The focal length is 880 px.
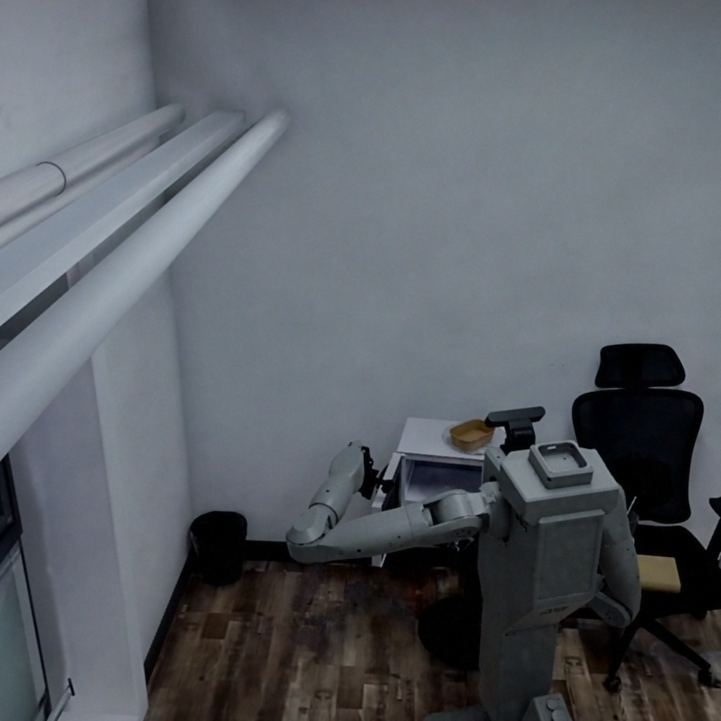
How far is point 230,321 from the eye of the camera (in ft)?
12.211

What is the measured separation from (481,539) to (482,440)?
605 millimetres

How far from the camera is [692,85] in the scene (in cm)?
324.6

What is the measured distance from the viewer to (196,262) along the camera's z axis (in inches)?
142.83

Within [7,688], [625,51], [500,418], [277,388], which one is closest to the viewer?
[500,418]

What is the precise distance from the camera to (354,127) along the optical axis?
337.5cm

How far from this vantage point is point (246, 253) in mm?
3599

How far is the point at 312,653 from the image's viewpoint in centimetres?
362.1

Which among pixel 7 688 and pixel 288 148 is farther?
pixel 288 148

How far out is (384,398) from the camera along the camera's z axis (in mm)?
3824

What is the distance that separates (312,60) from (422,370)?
1.327m

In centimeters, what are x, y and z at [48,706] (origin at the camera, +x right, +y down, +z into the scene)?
(-114.0, 126.3, 322.5)

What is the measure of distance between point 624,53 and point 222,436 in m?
2.267

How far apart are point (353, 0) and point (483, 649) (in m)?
2.283

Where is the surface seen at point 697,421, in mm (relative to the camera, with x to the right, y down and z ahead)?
(1363, 246, 3574)

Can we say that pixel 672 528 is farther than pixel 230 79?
Yes

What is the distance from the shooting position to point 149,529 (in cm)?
344.9
